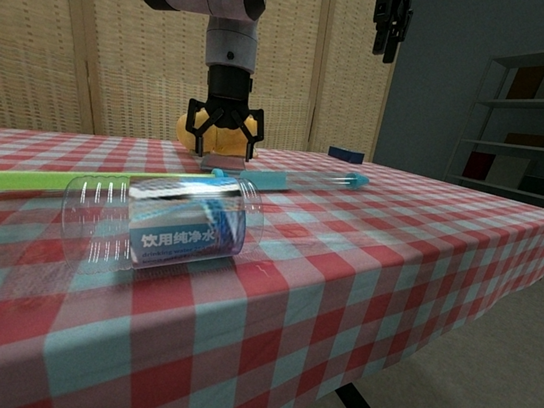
**How big is the depth gap between the dark blue box located at (332, 150) and the clear empty plastic bottle located at (107, 214)?**
Around 0.81 meters, I think.

**Camera distance of the surface at (138, 82)?**
Around 0.82 meters.

**The clear empty plastic bottle located at (107, 214) from the surface at (55, 326), distance?**
It's about 0.05 meters.

